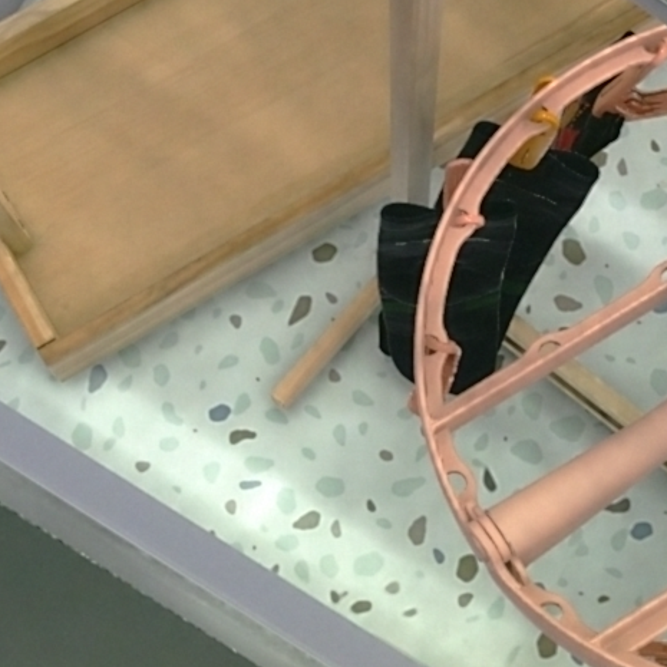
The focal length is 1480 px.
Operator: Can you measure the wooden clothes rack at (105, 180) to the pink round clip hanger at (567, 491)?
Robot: 573 mm.
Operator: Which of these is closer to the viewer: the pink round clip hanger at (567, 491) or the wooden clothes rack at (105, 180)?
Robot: The pink round clip hanger.
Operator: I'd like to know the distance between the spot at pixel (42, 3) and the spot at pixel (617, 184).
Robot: 425 mm.
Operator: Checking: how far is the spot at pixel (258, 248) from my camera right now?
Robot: 1001 mm.
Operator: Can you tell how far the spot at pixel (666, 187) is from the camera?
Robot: 1053 mm.
